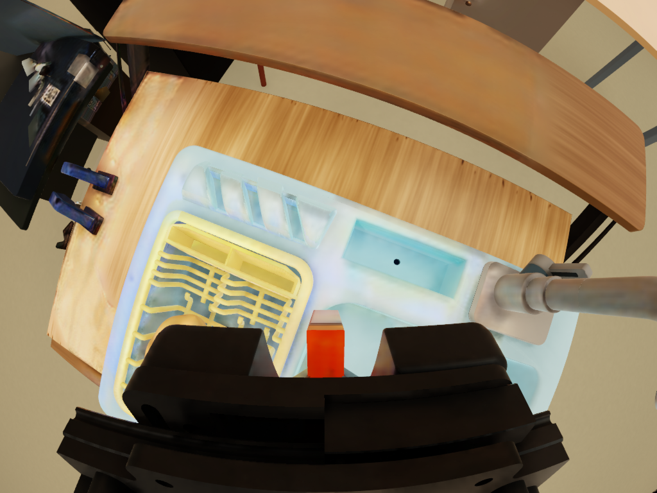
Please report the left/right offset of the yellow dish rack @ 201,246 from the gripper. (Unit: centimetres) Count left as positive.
+10.8
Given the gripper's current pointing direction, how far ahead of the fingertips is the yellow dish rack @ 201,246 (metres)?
0.126
